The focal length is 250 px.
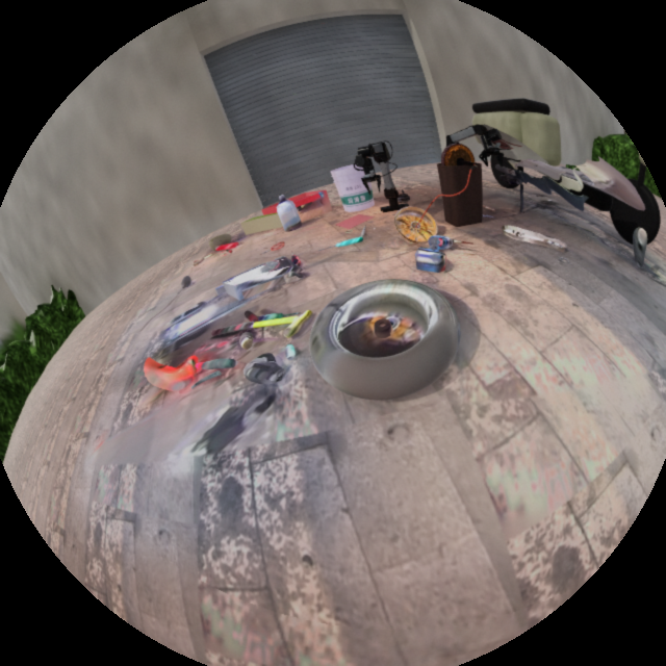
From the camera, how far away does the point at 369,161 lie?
107.3cm

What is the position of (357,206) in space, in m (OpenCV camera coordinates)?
(0.182, -0.939, 1.649)

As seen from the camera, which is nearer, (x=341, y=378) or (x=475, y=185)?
(x=341, y=378)

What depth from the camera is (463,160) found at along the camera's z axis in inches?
34.17

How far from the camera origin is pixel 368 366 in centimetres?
50.5

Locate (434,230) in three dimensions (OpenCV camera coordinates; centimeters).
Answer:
(49.9, -50.4, 106.3)

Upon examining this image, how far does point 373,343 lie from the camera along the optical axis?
62.1 cm

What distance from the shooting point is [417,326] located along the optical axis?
2.026 ft

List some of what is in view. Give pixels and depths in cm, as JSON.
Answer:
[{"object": "scooter wheel", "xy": [376, 334], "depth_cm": 63.4}, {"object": "blue cordless impact driver", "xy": [429, 254], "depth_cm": 81.6}]

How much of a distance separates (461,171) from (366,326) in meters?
0.946

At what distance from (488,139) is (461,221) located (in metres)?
0.588

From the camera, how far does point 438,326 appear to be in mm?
530

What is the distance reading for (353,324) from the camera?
0.695 metres

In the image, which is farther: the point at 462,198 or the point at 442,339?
the point at 462,198

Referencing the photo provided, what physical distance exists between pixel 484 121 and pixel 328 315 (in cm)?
206.8

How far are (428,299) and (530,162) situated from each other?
1173 mm

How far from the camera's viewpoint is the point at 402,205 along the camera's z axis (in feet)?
4.845

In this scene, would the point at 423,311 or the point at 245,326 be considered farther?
the point at 245,326
